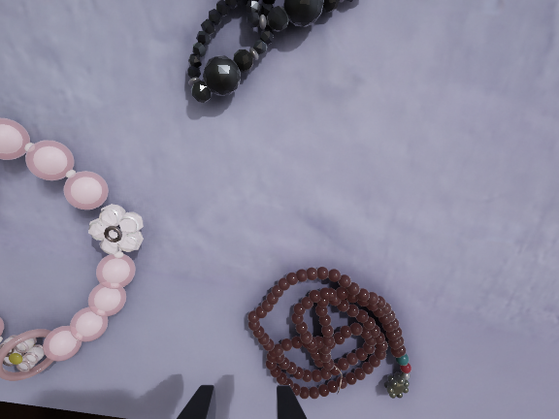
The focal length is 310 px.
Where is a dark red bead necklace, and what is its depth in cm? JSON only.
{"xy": [379, 305], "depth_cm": 11.8}
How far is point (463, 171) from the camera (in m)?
0.11
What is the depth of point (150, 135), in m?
0.10
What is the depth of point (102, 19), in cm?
9.2
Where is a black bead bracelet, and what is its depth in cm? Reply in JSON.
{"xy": [223, 82], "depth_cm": 8.9}
